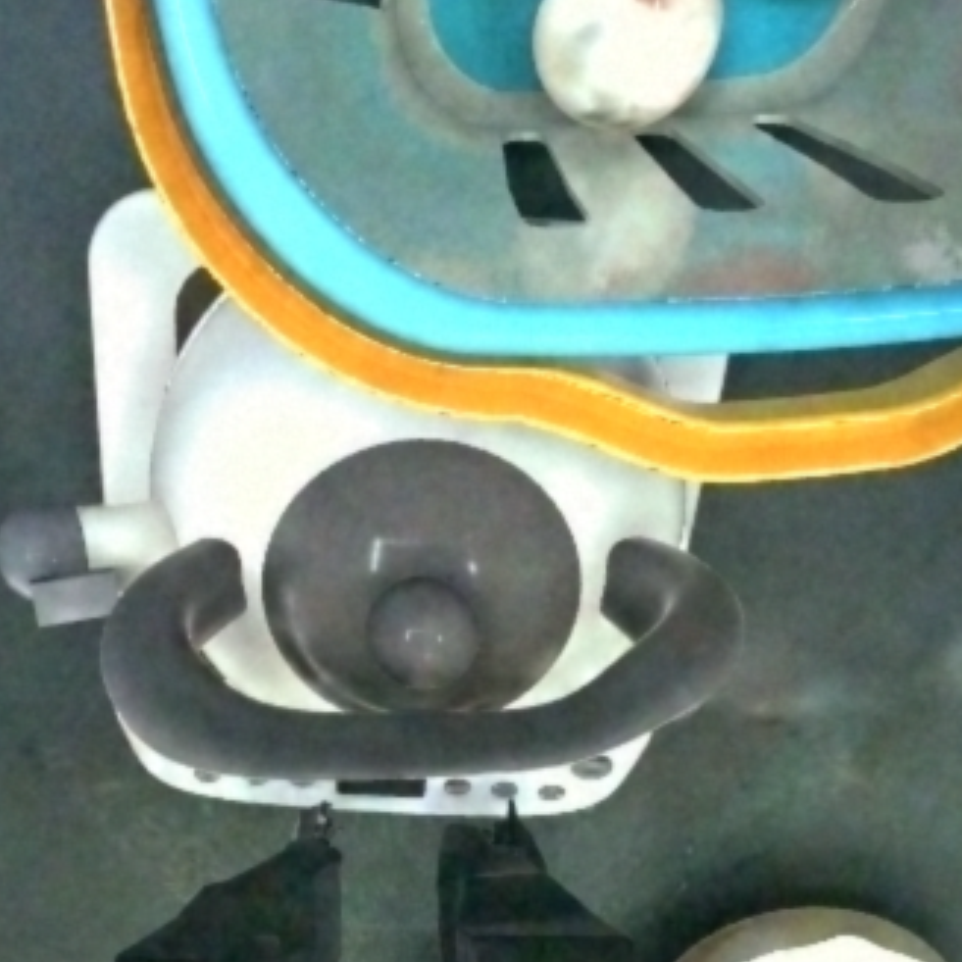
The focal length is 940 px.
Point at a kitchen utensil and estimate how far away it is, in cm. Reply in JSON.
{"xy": [648, 22], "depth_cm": 19.4}
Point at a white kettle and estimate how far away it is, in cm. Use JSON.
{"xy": [201, 528], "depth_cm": 18.2}
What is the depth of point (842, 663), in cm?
30.6
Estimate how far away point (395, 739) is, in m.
0.13
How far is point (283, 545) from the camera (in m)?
0.17
